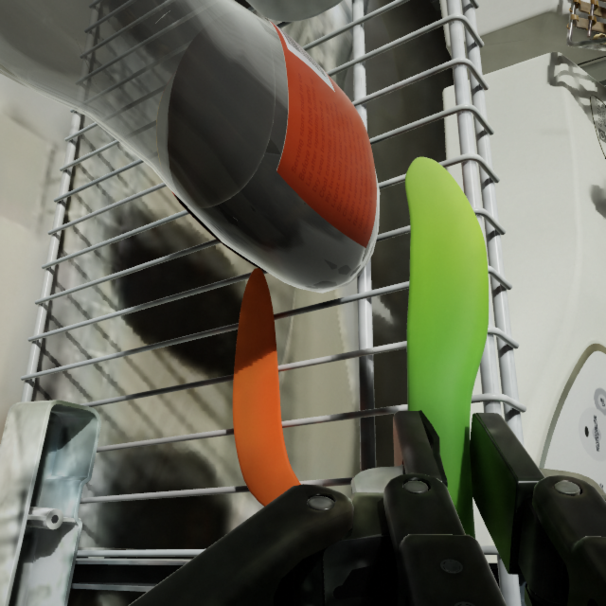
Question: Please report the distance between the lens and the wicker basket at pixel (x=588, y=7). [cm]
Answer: 50.5cm

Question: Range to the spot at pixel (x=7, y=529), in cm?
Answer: 30.1cm

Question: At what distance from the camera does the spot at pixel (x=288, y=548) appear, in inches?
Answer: 4.1in

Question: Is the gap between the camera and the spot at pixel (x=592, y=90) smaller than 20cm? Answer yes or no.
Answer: No

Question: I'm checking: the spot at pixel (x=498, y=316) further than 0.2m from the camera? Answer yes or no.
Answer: Yes

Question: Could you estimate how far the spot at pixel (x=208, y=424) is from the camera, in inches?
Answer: 22.7in

